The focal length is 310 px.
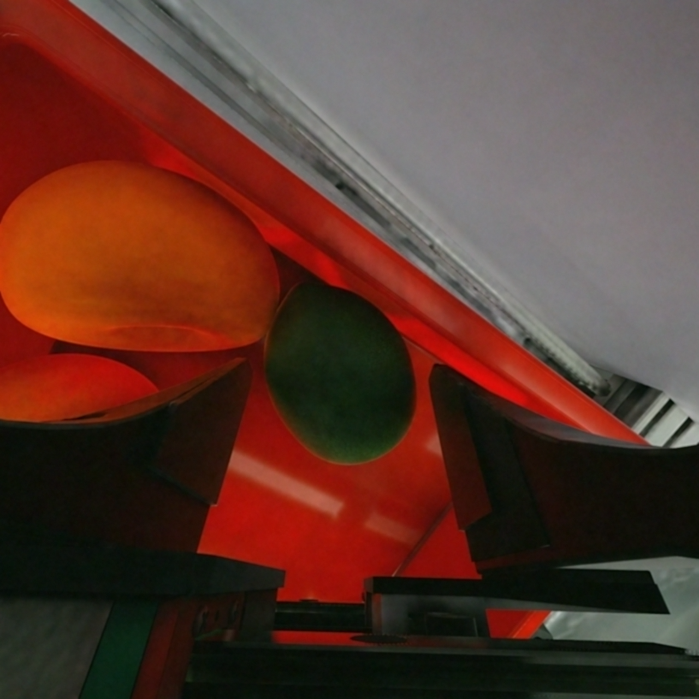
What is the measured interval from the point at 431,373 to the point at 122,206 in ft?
0.413

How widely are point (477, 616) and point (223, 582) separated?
57mm

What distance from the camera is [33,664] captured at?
0.023 metres

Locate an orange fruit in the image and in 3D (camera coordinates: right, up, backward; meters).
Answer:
(57, 237), at (-0.072, 0.028, -0.078)

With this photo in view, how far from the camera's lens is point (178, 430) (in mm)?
89

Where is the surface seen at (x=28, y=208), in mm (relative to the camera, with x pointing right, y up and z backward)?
(-82, 36, -80)

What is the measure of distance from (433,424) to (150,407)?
168 millimetres

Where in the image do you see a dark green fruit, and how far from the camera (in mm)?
[317, 384], 116 mm

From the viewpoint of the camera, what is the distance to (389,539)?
0.225 meters

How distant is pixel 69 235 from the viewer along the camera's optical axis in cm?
7.8

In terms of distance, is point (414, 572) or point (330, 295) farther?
point (414, 572)

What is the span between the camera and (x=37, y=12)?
0.072 m

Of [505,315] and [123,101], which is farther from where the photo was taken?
[505,315]

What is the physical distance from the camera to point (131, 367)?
0.164 m

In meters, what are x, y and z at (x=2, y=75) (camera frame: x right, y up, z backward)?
(-0.085, 0.067, -0.077)

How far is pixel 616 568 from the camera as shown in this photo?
66 mm

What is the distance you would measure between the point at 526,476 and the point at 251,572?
0.067 metres

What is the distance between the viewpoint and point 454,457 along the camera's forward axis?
118mm

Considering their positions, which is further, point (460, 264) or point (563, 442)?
point (460, 264)
